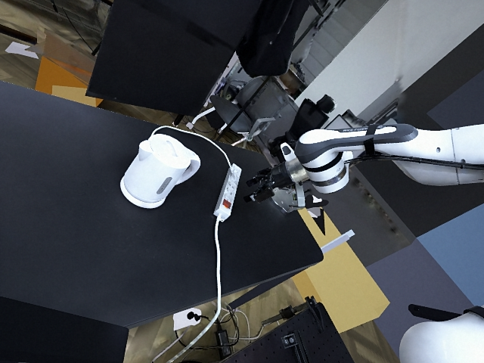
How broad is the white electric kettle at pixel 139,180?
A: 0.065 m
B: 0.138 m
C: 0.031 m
B
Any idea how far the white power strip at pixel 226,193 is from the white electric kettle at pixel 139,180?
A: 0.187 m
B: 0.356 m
B
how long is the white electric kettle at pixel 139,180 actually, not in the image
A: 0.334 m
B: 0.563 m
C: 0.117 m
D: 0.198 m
D
